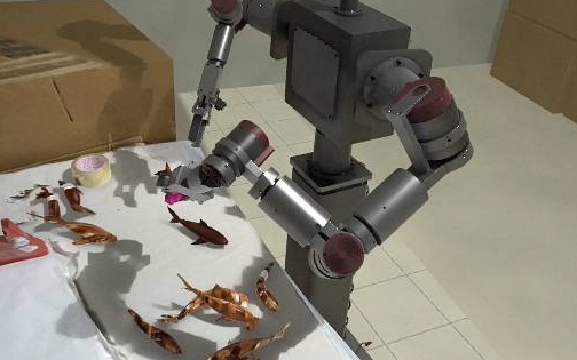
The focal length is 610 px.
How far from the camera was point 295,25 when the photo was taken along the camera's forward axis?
1.500 m

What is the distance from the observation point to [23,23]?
6.334 feet

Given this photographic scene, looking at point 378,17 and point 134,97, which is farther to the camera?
point 134,97

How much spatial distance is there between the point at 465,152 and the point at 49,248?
96.7cm

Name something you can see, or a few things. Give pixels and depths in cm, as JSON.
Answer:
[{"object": "clear packing tape roll", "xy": [86, 170], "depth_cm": 173.8}, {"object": "cardboard carton", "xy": [91, 101], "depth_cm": 175.3}]

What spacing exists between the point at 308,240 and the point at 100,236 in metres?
0.662

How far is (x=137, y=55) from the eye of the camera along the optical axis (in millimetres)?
1811

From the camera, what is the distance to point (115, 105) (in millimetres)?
1796

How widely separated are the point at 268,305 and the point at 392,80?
538 mm

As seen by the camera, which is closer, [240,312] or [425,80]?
[425,80]

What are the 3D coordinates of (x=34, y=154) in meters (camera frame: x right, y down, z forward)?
(-0.739, -0.073, 1.753)

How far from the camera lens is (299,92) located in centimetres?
154.9

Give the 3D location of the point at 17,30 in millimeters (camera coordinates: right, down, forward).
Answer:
(-852, -472, 1883)

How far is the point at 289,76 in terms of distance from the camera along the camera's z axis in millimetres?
1588

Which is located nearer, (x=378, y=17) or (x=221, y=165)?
(x=221, y=165)

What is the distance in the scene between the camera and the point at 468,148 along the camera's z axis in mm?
1127

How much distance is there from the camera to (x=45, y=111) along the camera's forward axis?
1.703 m

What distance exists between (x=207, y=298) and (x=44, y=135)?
0.807 metres
